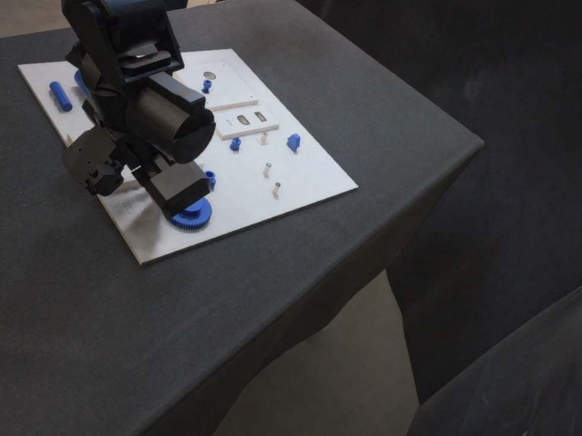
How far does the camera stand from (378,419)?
1.41m

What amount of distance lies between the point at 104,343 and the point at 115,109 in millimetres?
234

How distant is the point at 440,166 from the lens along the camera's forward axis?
0.96 metres

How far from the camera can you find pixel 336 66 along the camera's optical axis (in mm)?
1083

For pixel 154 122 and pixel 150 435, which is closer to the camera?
pixel 154 122

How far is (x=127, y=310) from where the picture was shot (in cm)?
54.6

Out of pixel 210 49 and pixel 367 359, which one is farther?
pixel 367 359

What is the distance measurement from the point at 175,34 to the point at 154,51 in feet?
0.28

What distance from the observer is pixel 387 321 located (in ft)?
5.43

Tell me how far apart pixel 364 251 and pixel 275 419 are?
72.0cm

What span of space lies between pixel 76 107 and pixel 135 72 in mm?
326

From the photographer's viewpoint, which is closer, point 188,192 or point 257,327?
point 188,192

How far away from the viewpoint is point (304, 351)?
147.1cm

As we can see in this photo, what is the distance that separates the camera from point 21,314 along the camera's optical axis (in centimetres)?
50.3

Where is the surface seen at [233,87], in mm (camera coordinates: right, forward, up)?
(-99, 869, 224)

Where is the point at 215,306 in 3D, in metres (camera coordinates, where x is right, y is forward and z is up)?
(-0.087, 0.585, -0.103)

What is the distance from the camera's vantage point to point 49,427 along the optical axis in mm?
444
